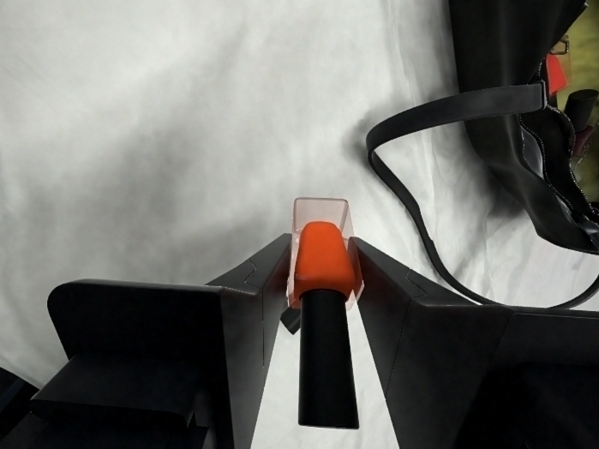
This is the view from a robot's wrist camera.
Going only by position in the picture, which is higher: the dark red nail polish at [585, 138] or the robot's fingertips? The dark red nail polish at [585, 138] is higher in the picture.
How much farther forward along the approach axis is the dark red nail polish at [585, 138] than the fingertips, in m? Roughly 0.133 m ahead of the tips.
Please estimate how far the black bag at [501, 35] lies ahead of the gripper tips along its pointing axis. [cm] Approx. 11.0 cm.
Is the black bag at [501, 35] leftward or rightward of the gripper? Pretty sure it's right.
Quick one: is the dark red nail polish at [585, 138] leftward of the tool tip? No
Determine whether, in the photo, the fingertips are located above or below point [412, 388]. The fingertips appear above point [412, 388] in the photo.
